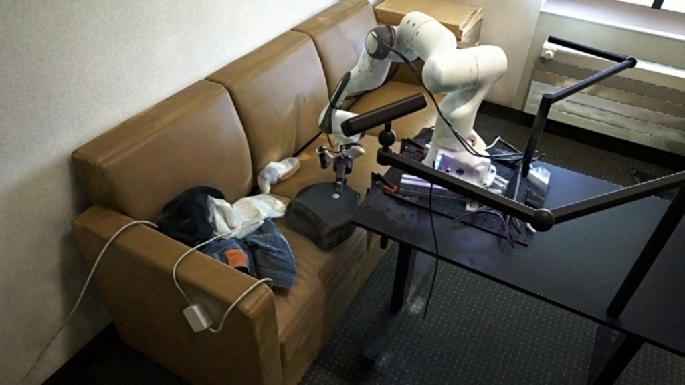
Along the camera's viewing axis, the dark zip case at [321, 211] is 1.78 m out.
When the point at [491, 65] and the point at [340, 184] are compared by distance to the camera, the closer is the point at [491, 65].
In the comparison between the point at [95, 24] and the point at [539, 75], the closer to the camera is the point at [95, 24].
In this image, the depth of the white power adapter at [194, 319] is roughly 1.38 m.
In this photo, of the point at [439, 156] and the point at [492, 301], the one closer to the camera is the point at [439, 156].
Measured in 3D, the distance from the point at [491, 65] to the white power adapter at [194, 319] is 1.07 m.
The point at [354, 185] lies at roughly 2.04 m from the camera.
